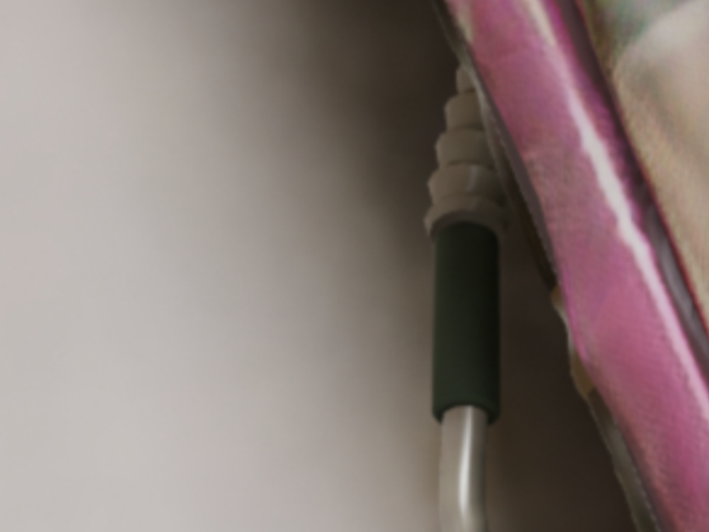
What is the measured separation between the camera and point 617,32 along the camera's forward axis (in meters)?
0.62

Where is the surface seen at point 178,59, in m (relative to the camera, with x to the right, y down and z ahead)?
(-0.099, -0.116, 1.048)

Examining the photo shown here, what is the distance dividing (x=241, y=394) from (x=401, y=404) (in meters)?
0.09

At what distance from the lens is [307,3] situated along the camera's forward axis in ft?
3.55

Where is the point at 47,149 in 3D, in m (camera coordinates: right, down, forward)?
(-0.166, -0.063, 1.007)

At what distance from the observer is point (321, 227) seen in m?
1.02

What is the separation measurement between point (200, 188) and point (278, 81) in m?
0.08

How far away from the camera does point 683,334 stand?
61.8cm

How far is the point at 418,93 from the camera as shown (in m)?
1.07

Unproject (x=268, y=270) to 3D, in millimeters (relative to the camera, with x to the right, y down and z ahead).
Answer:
(-46, 3, 1006)

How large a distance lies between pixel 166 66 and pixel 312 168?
101 millimetres

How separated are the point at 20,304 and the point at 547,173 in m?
0.39

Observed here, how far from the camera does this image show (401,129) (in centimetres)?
106.0

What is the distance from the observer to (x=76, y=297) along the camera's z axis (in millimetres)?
976

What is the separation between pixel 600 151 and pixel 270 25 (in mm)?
453

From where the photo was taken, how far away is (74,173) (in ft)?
3.30

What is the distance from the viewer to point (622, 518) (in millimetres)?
991
